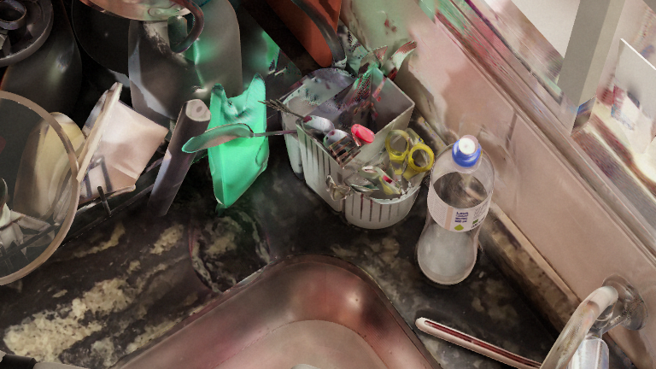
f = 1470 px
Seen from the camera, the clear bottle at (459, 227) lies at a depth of 1.4 m.
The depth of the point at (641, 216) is 1.3 m.
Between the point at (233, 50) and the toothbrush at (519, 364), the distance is 0.4 m.
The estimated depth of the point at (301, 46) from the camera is 1.6 m.
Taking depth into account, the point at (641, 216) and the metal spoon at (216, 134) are 0.4 m apart.
